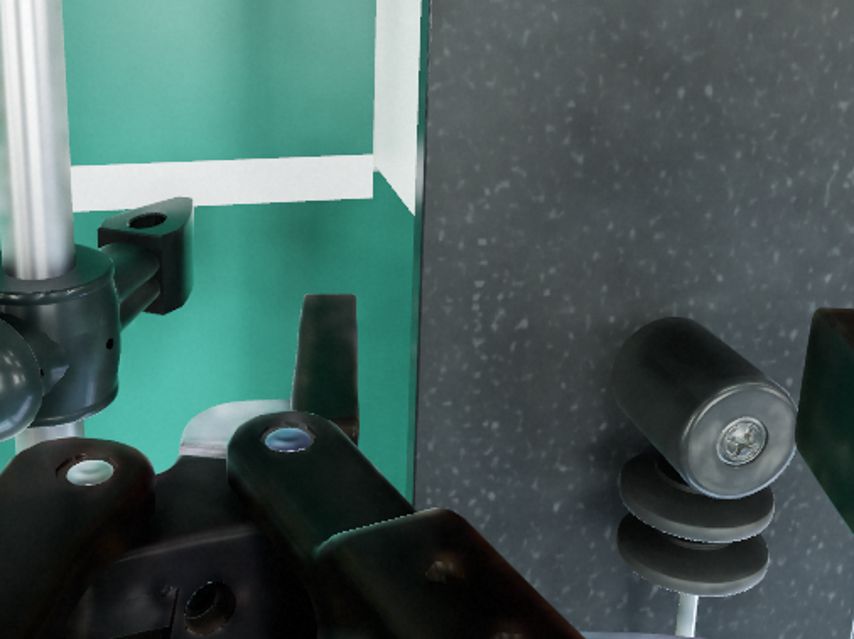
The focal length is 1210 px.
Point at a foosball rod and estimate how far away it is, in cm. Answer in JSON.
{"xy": [43, 297], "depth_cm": 25.8}
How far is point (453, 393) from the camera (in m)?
0.258
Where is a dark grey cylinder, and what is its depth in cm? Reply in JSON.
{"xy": [731, 456], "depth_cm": 23.8}
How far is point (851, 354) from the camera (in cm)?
15.1
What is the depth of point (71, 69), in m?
0.336
